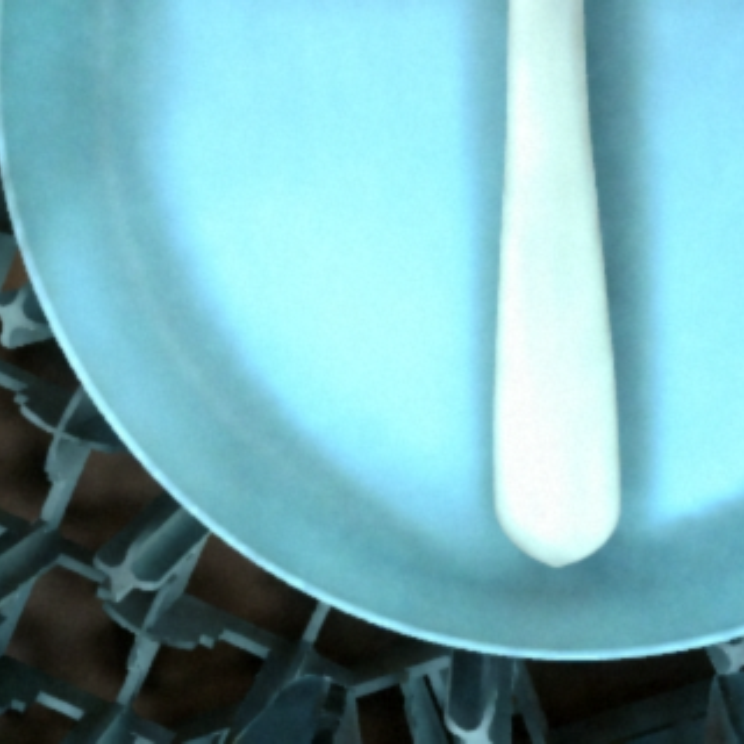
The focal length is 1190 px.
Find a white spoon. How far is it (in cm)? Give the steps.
Position in the image: (554, 208)
Edges: (500, 283), (606, 283)
Size in pixels = 606 - 500 = 106 px
Real size: about 1.8 cm
Distance = focal length * real size / size in pixels = 1190 * 1.8 / 106 = 20.2 cm
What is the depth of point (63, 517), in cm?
32.3
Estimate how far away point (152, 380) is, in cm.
20.6
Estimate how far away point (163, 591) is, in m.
0.29
